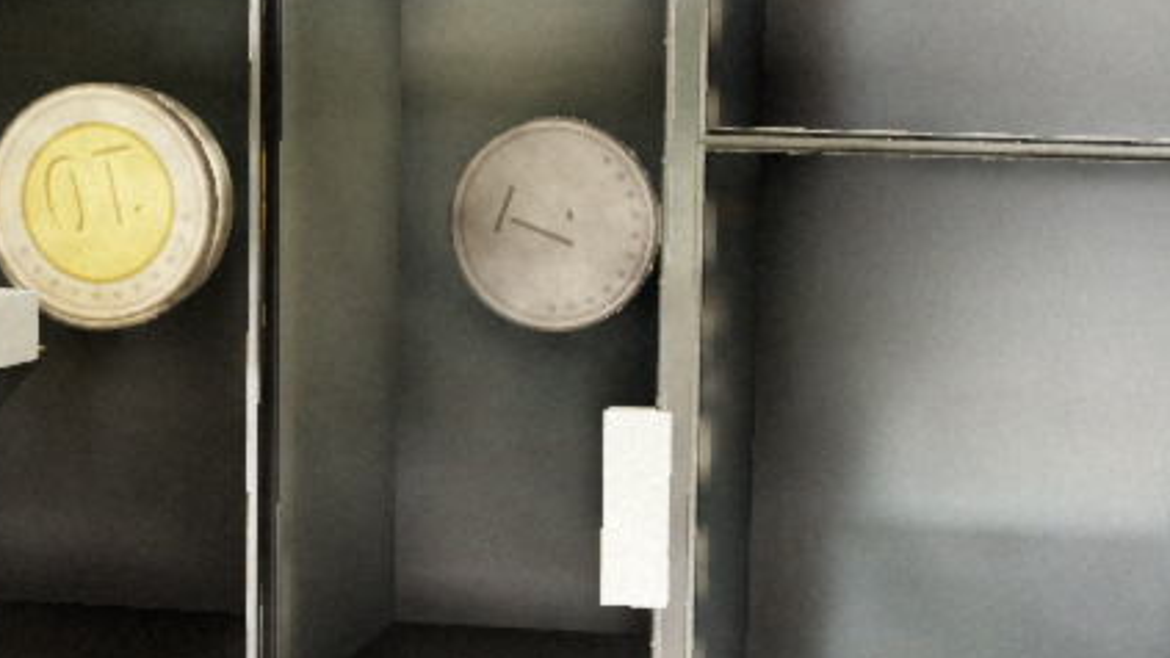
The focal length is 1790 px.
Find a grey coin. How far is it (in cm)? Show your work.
Position in the image: (571, 197)
Opposite edges: (554, 116), (554, 331)
Apparent size = 331 - 116 = 215 px
True size ≈ 2.4 cm
Depth = focal length · true size / apparent size = 1790 · 2.4 / 215 = 20.0 cm
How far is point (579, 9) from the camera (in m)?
0.200
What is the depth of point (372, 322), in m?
0.197
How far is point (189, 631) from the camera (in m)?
0.202
